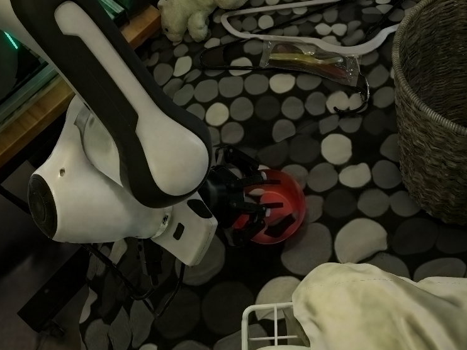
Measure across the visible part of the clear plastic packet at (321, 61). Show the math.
Actual size ≈ 16.7 cm
Edge pixels: (263, 49), (359, 69)
Apparent size = √((359 - 263)² + (69 - 49)²) = 98 px
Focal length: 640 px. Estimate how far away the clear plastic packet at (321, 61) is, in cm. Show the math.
Depth = focal length × actual size / apparent size = 640 × 16.7 / 98 = 109.1 cm
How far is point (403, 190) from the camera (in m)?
1.03
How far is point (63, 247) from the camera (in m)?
1.86
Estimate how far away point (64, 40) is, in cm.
50.8
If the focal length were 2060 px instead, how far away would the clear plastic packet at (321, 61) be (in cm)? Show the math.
Depth = focal length × actual size / apparent size = 2060 × 16.7 / 98 = 351.0 cm
